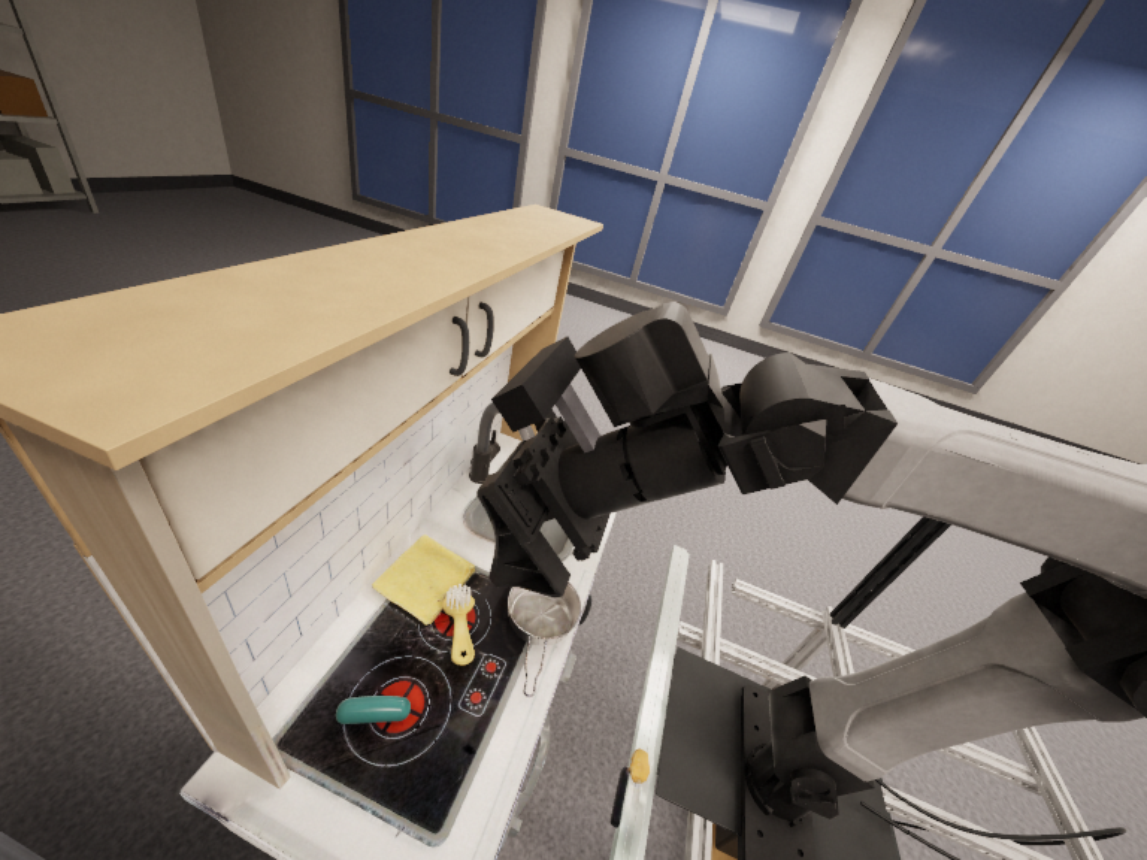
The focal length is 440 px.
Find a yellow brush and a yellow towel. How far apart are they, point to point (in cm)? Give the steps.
Yellow brush: at (457, 606), depth ~ 55.4 cm
Yellow towel: at (417, 574), depth ~ 60.0 cm
Gap in the image plane ~ 7.2 cm
Depth gap = 60.0 - 55.4 = 4.6 cm
Distance = sqrt(gap in the image plane**2 + depth gap**2) = sqrt(7.2**2 + 4.6**2) = 8.5 cm
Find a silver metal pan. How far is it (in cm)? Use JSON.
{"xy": [542, 611], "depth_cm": 59.8}
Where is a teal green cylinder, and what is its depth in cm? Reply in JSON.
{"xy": [365, 706], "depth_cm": 44.6}
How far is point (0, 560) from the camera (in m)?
1.11
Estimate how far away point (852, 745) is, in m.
0.36
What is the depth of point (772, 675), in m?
0.63
